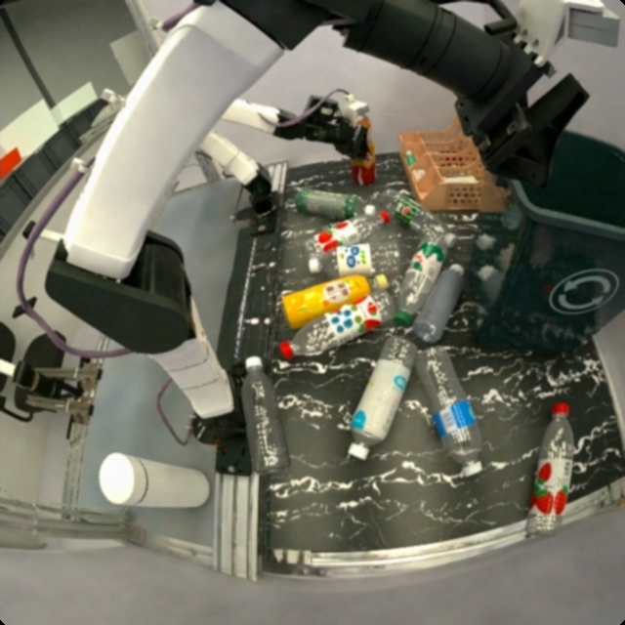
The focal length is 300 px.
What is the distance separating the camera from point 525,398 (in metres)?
0.45

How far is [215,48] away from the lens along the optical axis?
0.328 ft

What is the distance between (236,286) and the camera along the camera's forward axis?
0.73 meters

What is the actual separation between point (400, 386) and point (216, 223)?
746 millimetres

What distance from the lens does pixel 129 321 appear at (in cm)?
19.8

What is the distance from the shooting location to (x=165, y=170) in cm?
14.7

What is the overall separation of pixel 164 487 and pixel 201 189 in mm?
1036

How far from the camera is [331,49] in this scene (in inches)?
26.59

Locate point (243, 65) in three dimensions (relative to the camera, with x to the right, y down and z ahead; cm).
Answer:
(-3.4, -12.3, 11.3)

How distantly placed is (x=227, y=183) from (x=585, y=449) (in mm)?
1306

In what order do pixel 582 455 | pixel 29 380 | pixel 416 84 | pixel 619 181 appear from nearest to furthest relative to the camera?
1. pixel 619 181
2. pixel 582 455
3. pixel 29 380
4. pixel 416 84

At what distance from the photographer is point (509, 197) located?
0.987 ft

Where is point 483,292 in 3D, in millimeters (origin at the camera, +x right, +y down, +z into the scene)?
(303, -35, 474)

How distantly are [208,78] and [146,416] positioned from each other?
0.67 metres

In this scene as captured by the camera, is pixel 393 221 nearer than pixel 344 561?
No

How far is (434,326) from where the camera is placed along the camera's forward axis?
1.672 ft
